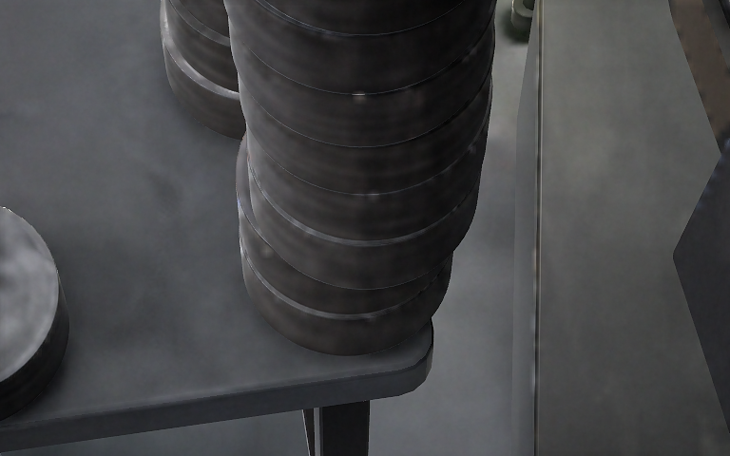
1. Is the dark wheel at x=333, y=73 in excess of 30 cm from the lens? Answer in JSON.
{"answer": true}
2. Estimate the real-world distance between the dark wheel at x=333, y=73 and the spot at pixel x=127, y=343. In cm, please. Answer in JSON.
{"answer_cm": 28.1}
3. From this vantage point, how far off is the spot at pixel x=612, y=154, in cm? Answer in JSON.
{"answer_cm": 133.4}
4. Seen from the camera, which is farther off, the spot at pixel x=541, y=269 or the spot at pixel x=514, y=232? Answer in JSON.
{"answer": "spot at pixel x=514, y=232"}
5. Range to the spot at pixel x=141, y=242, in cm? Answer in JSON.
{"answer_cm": 96.6}
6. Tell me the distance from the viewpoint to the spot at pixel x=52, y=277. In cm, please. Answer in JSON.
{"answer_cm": 91.3}
